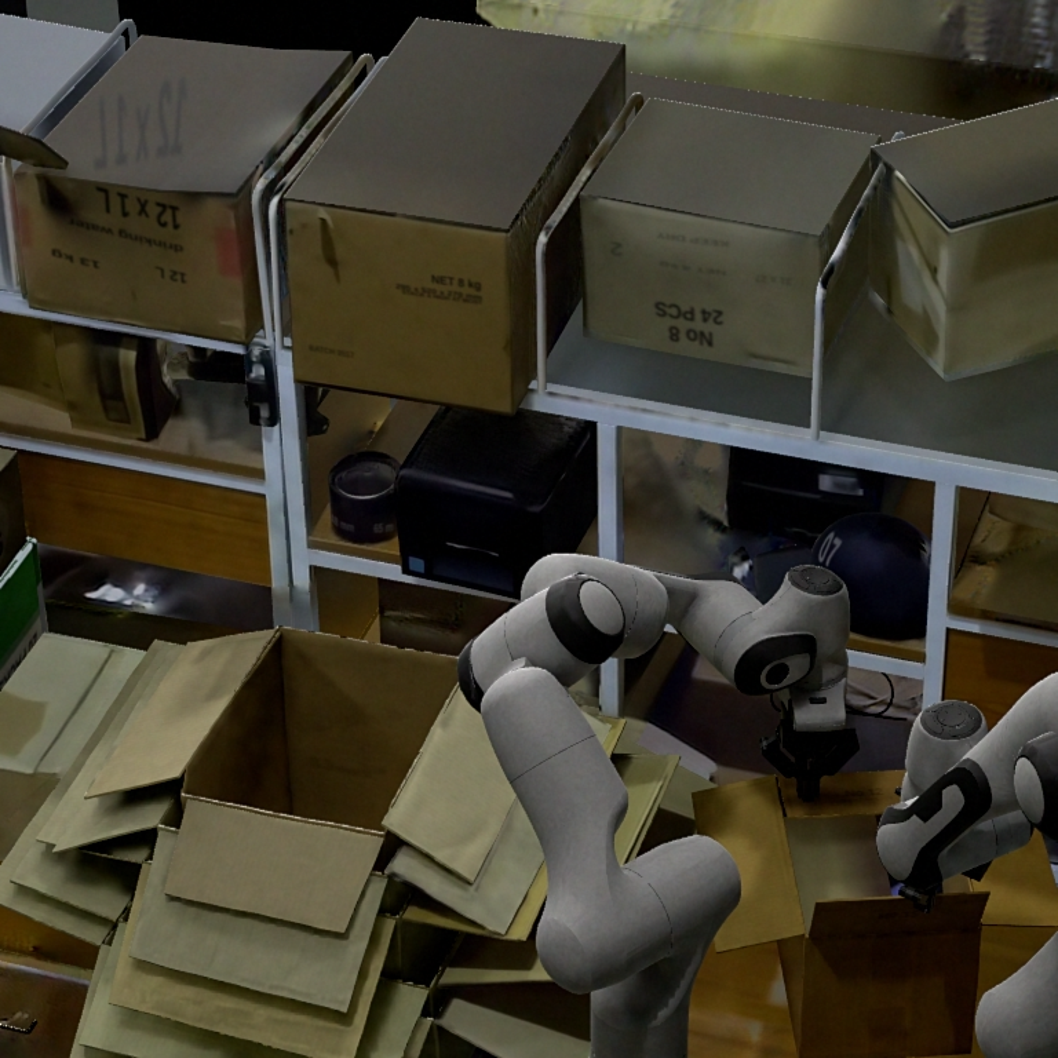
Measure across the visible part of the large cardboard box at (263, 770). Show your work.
Actual size ≈ 50.3 cm
Endpoints: (118, 745), (506, 814)
Size in the image = √((506 - 118)² + (814 - 745)²) = 394 px
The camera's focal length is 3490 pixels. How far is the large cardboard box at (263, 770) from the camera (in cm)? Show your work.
Distance = focal length × actual size / size in the image = 3490 × 50.3 / 394 = 445.6 cm
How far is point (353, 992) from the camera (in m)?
4.104
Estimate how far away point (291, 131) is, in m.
4.544
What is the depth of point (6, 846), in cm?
469.3
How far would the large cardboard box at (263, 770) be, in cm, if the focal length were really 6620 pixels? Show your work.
Distance = focal length × actual size / size in the image = 6620 × 50.3 / 394 = 845.1 cm
